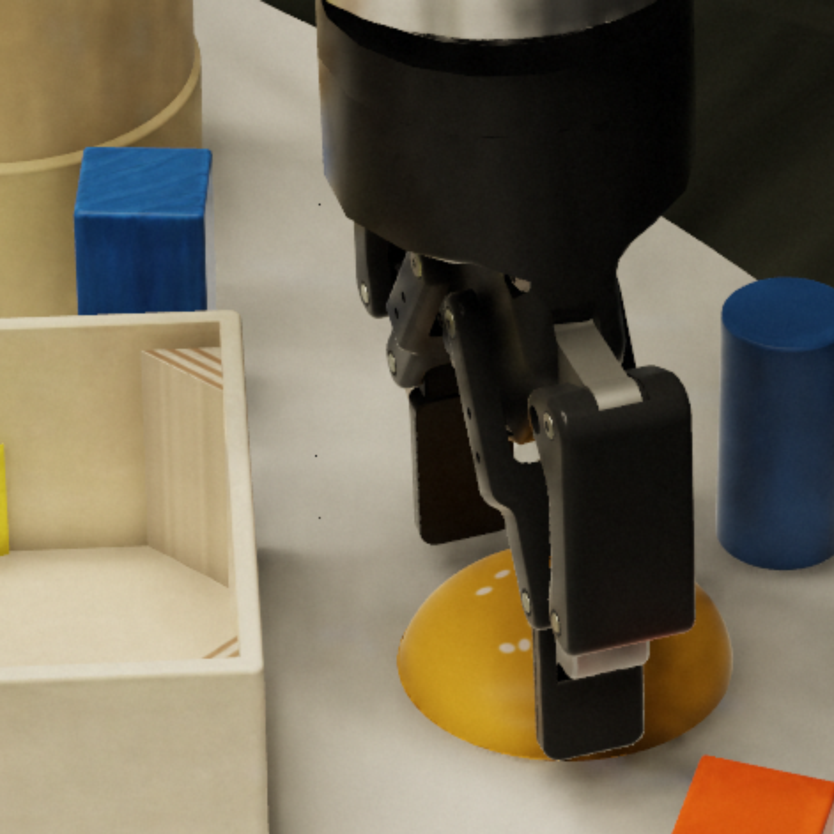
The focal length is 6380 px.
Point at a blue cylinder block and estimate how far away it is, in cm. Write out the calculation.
Pixel: (764, 489)
Edges: (779, 570), (789, 278)
Size in the image = sqrt((789 - 779)^2 + (570 - 278)^2) = 292 px
Actual size: about 6.5 cm
Distance = focal length * actual size / size in the image = 6380 * 6.5 / 292 = 142.0 cm
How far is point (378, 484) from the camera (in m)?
1.42
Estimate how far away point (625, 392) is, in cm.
125.1
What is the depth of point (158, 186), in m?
1.41
